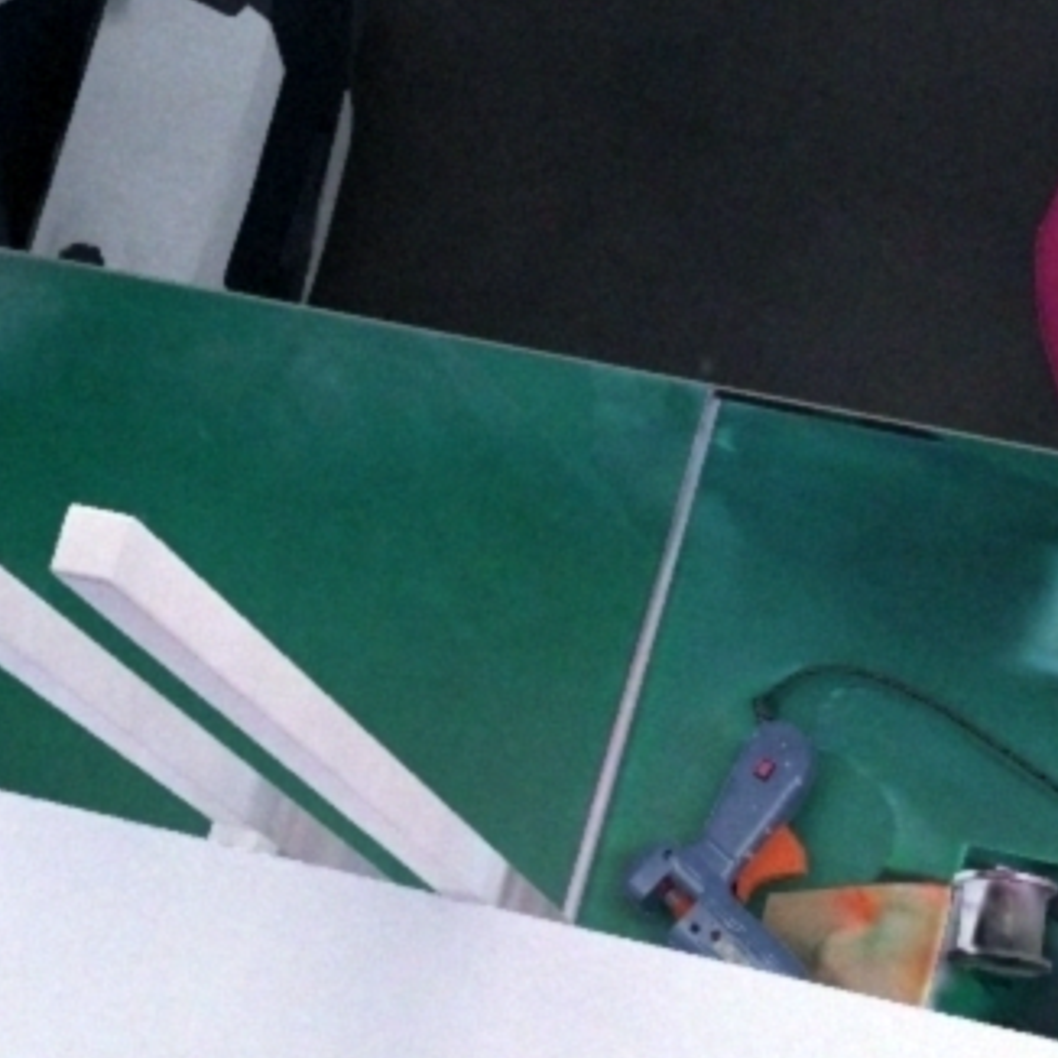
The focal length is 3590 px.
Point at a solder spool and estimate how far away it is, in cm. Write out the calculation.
Pixel: (1001, 929)
Opposite edges: (960, 917), (1044, 926)
Apparent span = √((1044 − 960)² + (926 − 917)²) = 84 px
Actual span ≈ 5.4 cm
Distance = focal length × actual span ÷ apparent span = 3590 × 5.4 ÷ 84 = 230.8 cm
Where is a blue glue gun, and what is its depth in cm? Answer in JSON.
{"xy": [761, 803], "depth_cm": 235.7}
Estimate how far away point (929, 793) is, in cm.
236.9
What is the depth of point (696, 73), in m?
3.418
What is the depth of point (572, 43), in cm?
345.3
